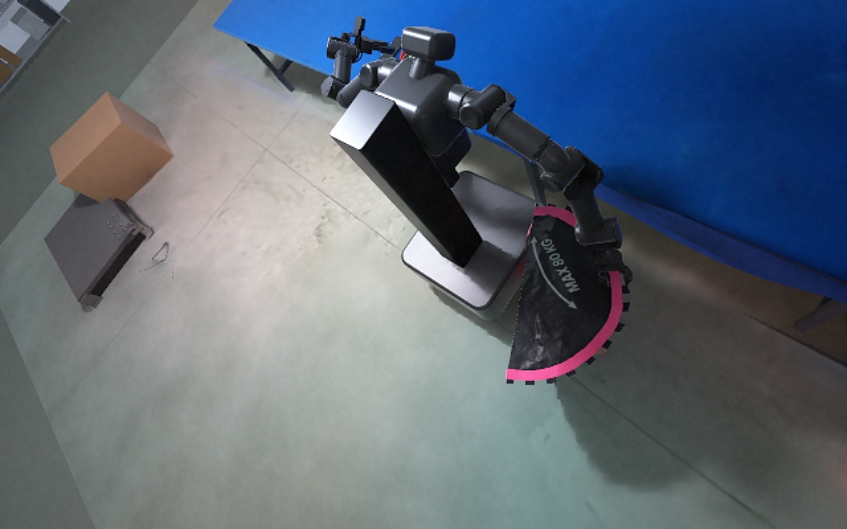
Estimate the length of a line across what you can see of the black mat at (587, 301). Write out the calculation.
Actual span: about 40.3 cm
Opposite edges: (520, 291), (628, 307)
Span in pixels = sqrt((628 - 520)^2 + (307 - 291)^2) = 109 px
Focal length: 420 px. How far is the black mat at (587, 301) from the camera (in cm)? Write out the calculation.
Depth = focal length * actual span / span in pixels = 420 * 40.3 / 109 = 155.3 cm
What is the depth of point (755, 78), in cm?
146.7
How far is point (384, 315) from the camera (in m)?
2.51
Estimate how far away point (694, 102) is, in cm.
151.8
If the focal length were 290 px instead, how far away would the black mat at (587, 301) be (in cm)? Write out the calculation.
Depth = focal length * actual span / span in pixels = 290 * 40.3 / 109 = 107.2 cm
